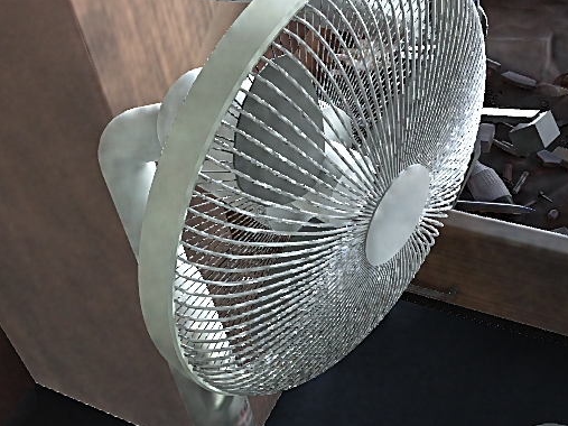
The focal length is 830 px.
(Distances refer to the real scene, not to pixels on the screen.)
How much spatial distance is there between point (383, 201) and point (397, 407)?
3.140 ft

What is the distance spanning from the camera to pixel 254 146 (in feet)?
1.366

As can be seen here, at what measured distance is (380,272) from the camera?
504mm

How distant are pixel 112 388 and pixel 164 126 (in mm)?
884

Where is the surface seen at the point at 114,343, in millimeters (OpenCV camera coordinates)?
(-246, 190, 1194)

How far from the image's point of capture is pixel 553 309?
741 mm

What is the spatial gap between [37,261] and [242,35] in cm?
81.5

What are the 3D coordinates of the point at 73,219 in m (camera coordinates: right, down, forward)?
(-0.255, 0.007, 0.992)

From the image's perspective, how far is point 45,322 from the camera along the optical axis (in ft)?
4.135

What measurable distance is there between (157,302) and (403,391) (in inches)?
40.09

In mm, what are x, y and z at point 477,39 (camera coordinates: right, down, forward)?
(115, -103, 503)

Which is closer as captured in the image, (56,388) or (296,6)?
(296,6)

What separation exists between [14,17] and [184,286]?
31.0 centimetres

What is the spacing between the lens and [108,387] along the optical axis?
4.357 feet

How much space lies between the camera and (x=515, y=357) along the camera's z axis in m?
1.389

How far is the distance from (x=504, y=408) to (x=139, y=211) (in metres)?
0.890

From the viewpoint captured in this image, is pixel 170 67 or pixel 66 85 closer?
pixel 66 85

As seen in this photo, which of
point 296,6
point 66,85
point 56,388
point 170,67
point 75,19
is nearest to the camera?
point 296,6

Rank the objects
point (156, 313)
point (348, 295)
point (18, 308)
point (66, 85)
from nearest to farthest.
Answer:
point (156, 313)
point (348, 295)
point (66, 85)
point (18, 308)

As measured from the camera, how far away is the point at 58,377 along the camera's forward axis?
4.604 feet

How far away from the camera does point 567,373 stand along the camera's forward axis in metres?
1.355

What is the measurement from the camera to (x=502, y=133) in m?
0.878

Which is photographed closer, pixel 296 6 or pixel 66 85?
pixel 296 6
